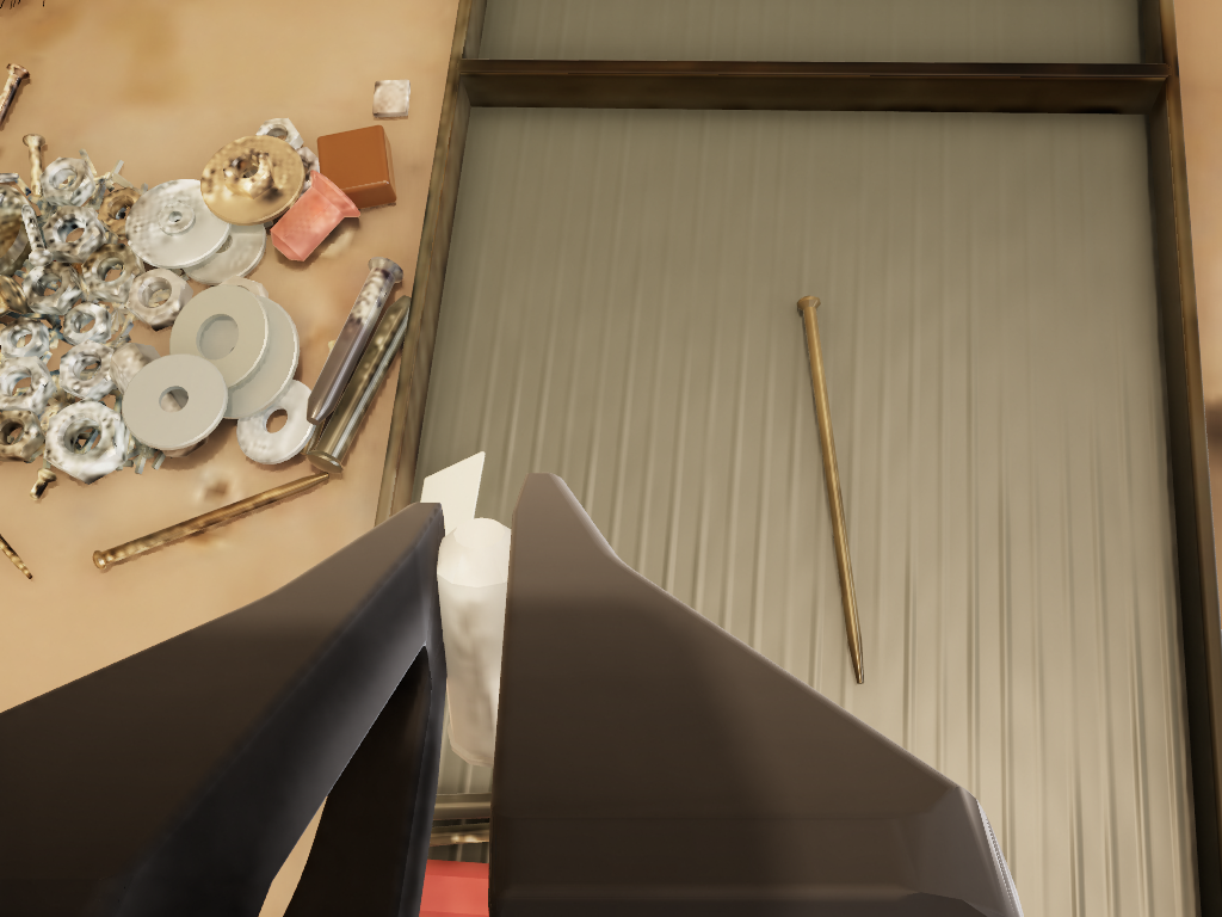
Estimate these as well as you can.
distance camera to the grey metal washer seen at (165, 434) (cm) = 26.8
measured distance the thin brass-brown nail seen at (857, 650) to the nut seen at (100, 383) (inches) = 6.4
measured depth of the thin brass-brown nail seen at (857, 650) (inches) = 9.6
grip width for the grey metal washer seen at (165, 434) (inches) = 0.8
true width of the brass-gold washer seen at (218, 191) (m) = 0.023
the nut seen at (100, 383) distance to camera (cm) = 28.2
